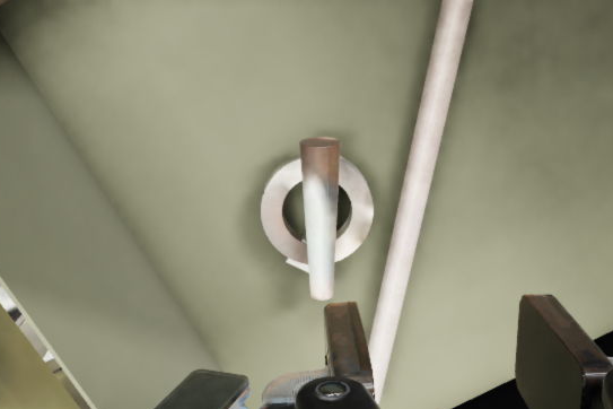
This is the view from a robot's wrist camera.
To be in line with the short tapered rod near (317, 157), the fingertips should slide 0.015 metres to the left.
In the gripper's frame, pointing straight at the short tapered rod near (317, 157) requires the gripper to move down.
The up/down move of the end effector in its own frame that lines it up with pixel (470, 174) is 0.035 metres down.
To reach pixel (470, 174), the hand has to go right.
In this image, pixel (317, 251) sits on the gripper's left.
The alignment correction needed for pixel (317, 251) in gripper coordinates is 0.015 metres to the left and 0.071 metres down.
